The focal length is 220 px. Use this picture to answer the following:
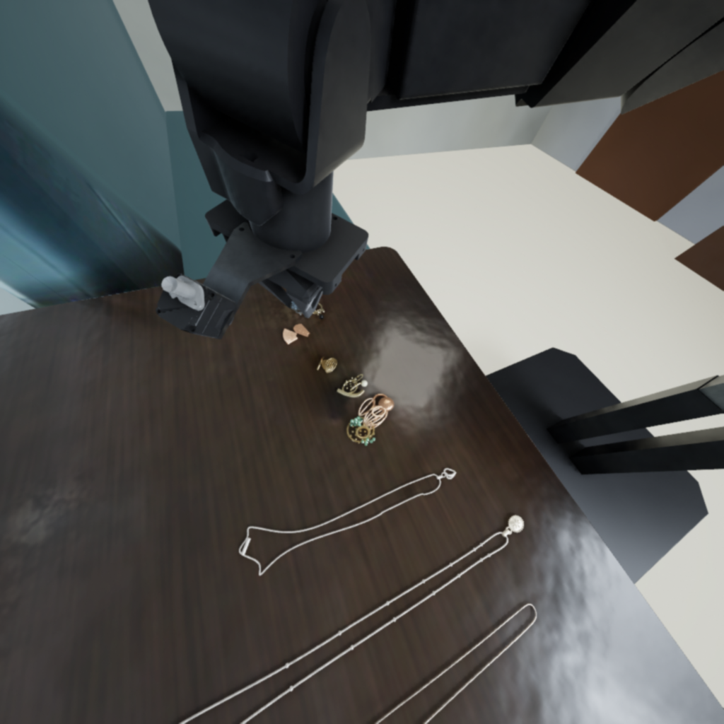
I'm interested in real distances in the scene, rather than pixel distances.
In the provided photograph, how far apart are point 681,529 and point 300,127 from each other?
3.914 feet

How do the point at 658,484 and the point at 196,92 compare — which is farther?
the point at 658,484

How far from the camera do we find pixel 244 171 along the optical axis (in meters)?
0.109

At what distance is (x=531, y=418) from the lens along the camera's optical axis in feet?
2.428

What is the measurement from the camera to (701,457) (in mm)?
441

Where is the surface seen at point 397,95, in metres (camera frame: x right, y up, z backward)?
(0.021, 0.159, -0.134)

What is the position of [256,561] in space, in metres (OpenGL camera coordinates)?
(-0.084, -0.160, -0.179)

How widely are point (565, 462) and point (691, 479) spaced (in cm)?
39.7

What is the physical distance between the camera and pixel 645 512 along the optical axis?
2.077ft

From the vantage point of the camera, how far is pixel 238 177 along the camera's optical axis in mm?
112

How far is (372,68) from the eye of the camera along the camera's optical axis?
0.379ft

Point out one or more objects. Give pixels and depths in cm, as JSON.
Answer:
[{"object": "silver beaded necklace", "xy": [515, 524], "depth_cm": 20.5}]

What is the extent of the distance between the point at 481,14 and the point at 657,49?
12.4 cm

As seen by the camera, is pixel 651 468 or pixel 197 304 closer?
pixel 197 304

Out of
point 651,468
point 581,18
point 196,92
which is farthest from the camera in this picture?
point 651,468

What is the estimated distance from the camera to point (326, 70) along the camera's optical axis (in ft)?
0.263

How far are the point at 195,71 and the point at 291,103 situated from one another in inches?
1.81

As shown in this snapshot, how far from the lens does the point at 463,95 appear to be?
0.146m
